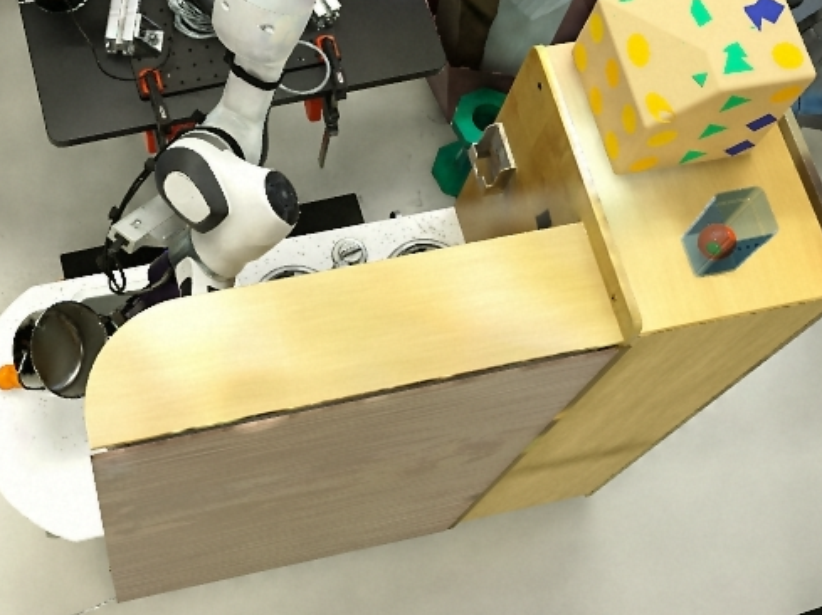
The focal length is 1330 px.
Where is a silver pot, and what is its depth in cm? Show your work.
Pixel: (59, 348)
Edges: (38, 392), (76, 300)
Size in the image = sqrt((76 - 38)^2 + (392 - 300)^2) = 100 px
Actual size: about 13.4 cm
Distance = focal length * actual size / size in the image = 1330 * 13.4 / 100 = 178.2 cm
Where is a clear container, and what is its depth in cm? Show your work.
Pixel: (755, 214)
Edges: (689, 264), (766, 196)
Size in the image = sqrt((766 - 689)^2 + (264 - 196)^2) = 103 px
Actual size: about 11.8 cm
Distance = focal length * actual size / size in the image = 1330 * 11.8 / 103 = 152.4 cm
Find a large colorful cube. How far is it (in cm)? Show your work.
Pixel: (691, 78)
Edges: (583, 90), (806, 51)
Size in the image = sqrt((806 - 583)^2 + (90 - 51)^2) = 226 px
Actual size: about 25.3 cm
Distance = focal length * actual size / size in the image = 1330 * 25.3 / 226 = 148.9 cm
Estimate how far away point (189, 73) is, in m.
1.928
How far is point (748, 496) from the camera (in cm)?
250.2
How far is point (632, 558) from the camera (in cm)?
244.5
